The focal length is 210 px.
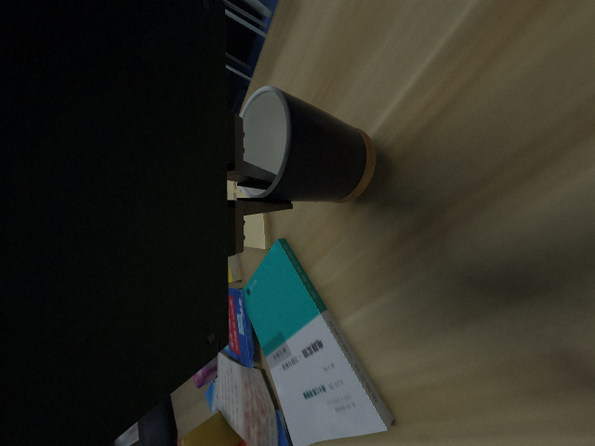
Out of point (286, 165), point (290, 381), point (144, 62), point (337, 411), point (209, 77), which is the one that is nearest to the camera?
point (144, 62)

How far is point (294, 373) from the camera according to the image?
0.329 m

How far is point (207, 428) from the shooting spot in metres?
0.487

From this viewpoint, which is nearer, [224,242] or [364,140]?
[224,242]

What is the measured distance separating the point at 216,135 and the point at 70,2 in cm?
4.4

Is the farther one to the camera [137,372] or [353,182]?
[353,182]

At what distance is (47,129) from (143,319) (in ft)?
0.172

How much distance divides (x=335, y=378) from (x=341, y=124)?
0.301 metres

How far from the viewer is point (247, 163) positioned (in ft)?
0.384

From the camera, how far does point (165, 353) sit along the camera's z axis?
69mm

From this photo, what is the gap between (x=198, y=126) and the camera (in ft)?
0.250

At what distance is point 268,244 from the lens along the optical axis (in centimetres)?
37.6

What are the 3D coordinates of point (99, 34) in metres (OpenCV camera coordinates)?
(-0.048, -0.046, 0.050)

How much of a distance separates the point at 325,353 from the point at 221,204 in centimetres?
27.4

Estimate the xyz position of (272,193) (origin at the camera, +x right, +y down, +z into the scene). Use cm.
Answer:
(-1.7, -2.0, 14.2)

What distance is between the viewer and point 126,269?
0.058 m

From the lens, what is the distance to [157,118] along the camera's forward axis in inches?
2.49
